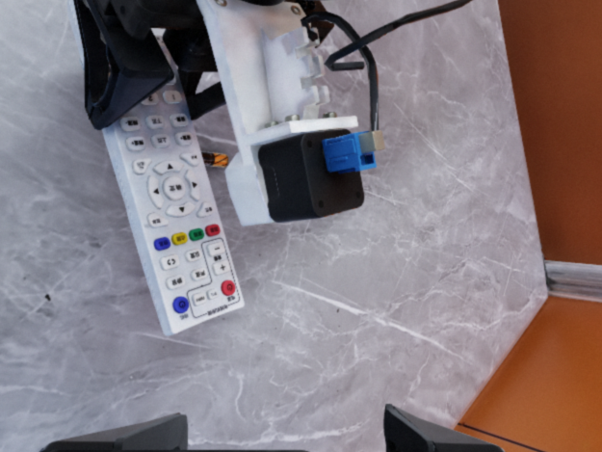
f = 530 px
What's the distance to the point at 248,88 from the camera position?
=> ~20.3cm
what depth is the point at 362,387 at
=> ~54.7cm
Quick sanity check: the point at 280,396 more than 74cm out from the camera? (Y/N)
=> N
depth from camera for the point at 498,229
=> ~73.7cm
